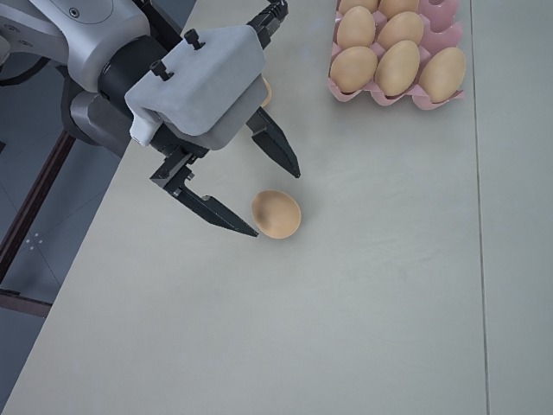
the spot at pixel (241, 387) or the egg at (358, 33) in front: the spot at pixel (241, 387)
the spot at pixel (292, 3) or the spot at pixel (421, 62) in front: the spot at pixel (421, 62)
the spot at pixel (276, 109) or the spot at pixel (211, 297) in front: the spot at pixel (211, 297)
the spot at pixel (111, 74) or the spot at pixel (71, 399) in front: the spot at pixel (111, 74)
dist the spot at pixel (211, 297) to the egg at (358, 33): 0.312 m
